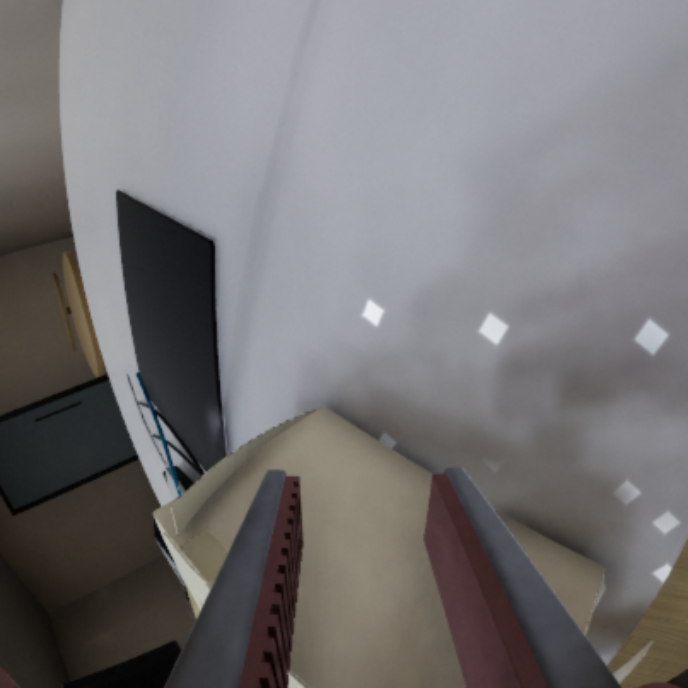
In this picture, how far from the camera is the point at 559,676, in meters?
It's 0.027 meters away.
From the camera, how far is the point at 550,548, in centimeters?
It's roughly 10.0 centimeters from the lens.
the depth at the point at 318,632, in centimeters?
7.8 centimeters.
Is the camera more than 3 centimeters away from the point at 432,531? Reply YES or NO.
YES.
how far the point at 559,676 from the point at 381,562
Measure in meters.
I get 0.077 meters.
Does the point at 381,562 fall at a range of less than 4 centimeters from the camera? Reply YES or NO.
NO.
